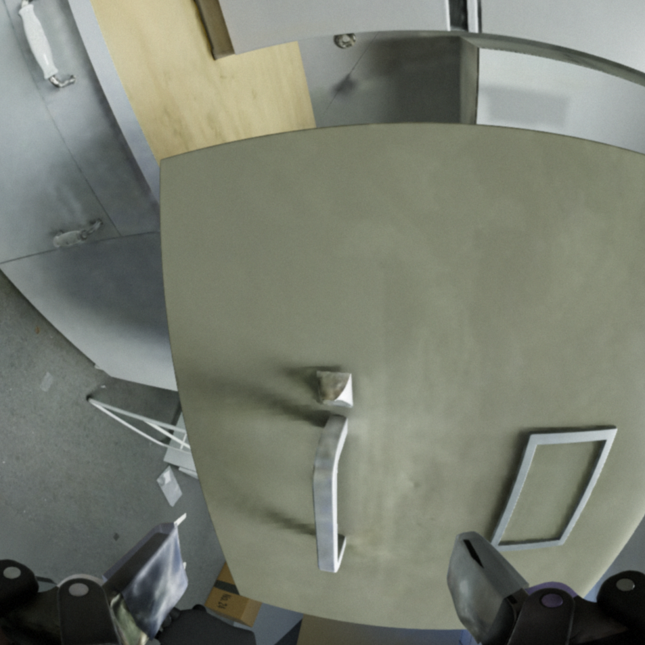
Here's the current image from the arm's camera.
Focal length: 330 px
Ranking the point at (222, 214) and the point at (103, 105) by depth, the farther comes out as the point at (103, 105).
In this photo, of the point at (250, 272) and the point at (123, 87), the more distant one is the point at (123, 87).
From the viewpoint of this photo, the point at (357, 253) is 127mm away.
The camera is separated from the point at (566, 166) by 95mm.
